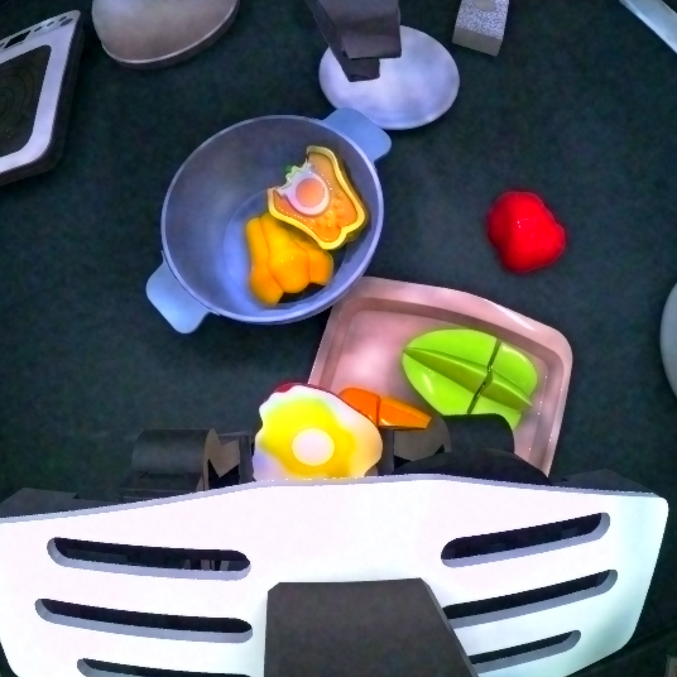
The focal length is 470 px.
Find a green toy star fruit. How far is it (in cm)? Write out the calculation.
Location: (467, 353)
Edges: (433, 406), (453, 329)
Apparent size = sqrt((453 - 433)^2 + (406 - 329)^2) = 80 px
Physical size: about 4.3 cm
Depth = focal length * physical size / apparent size = 470 * 4.3 / 80 = 25.3 cm
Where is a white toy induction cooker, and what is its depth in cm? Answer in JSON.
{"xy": [34, 95], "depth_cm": 30.6}
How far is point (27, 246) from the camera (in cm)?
32.6
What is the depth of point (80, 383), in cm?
30.2
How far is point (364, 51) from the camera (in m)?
0.11
